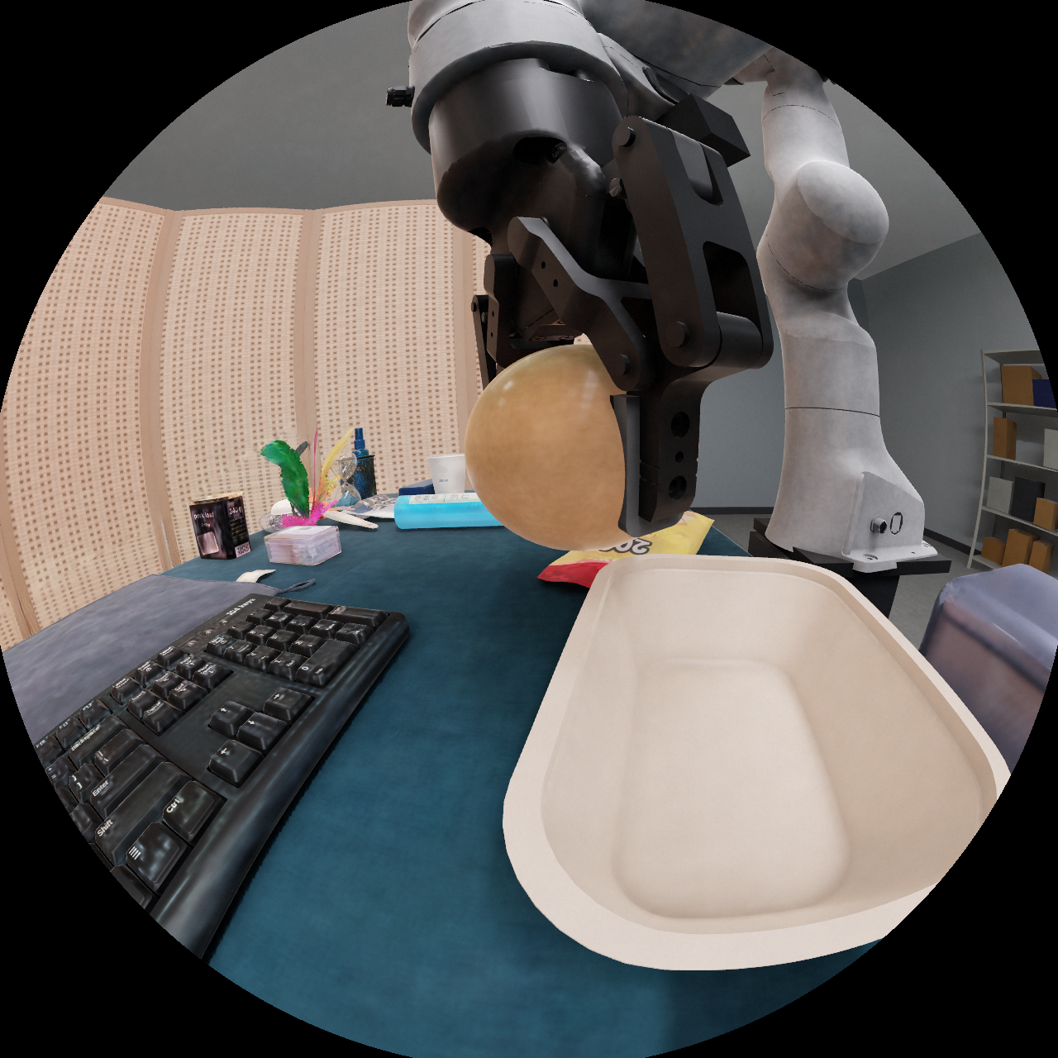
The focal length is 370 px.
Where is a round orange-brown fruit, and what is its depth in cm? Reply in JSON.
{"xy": [519, 459], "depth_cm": 9.2}
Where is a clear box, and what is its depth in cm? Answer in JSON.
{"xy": [287, 545], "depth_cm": 35.0}
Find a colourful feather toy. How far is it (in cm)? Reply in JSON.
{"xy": [291, 467], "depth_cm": 43.4}
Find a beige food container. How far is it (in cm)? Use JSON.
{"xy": [722, 756], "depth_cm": 11.0}
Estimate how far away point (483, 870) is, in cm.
7.7
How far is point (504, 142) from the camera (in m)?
0.064
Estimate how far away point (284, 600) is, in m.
0.215
